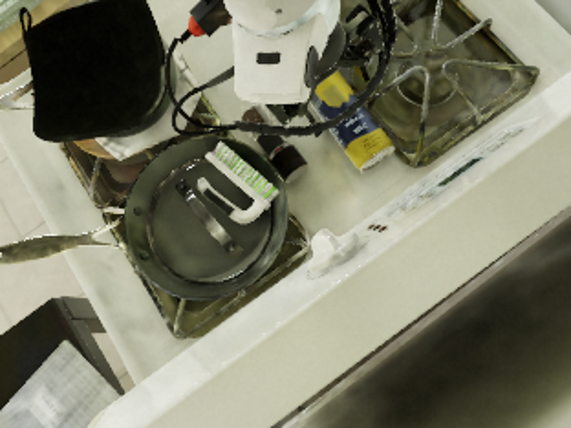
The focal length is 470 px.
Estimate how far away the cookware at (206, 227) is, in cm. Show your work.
Physical size: about 16.6 cm
Edge pixels: (153, 192), (256, 261)
Apparent size = sqrt((256 - 153)^2 + (261 - 192)^2) = 124 px
Distance from the camera = focal length * physical size / apparent size = 470 * 16.6 / 124 = 62.9 cm
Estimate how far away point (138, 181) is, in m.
0.60
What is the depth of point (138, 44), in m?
0.58
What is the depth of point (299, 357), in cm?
34.8
